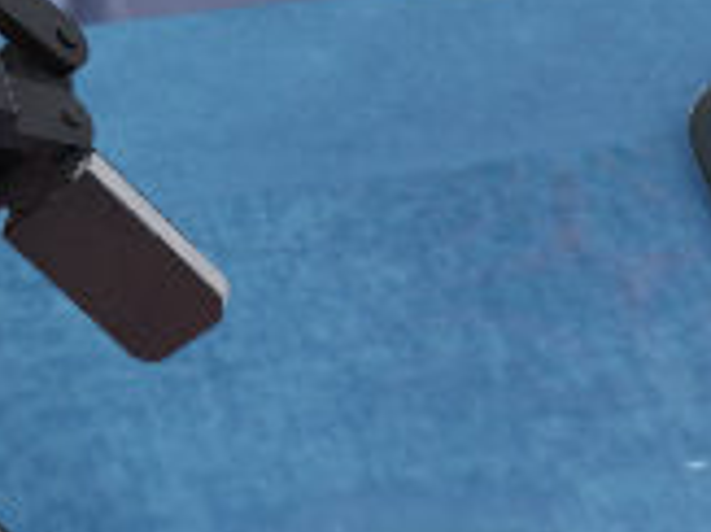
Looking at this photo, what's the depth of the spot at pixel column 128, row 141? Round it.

77 cm

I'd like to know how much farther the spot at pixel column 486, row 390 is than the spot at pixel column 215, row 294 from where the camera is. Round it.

22 cm

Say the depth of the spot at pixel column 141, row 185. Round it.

76 cm

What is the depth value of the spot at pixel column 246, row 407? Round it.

69 cm

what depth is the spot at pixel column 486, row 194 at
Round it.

76 cm

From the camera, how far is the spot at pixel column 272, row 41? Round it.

81 cm

